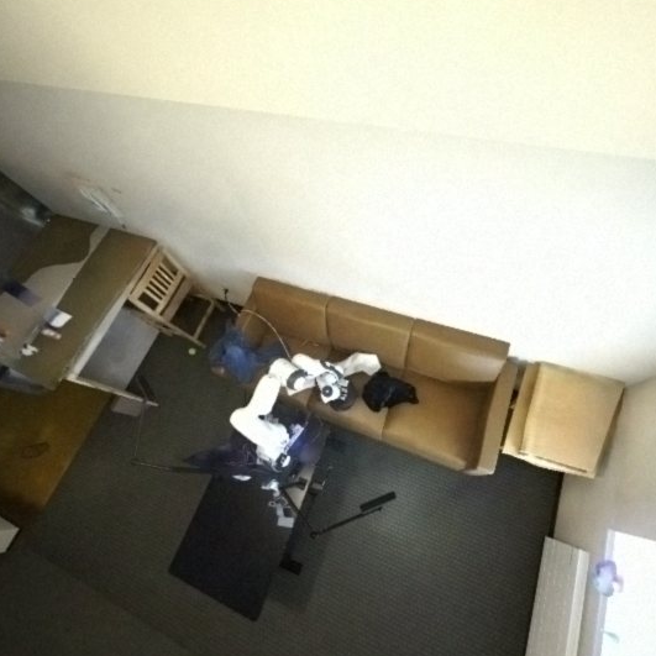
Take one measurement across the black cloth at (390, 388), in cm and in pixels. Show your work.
True size ~ 35.5 cm
Opposite edges: (362, 395), (411, 384)
Apparent size = sqrt((411 - 362)**2 + (395 - 384)**2) = 50 px
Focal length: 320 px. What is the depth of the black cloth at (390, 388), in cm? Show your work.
Distance = focal length * true size / apparent size = 320 * 35.5 / 50 = 227.2 cm
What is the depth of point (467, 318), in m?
1.824
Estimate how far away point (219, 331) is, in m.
3.193
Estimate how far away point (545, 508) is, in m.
2.278
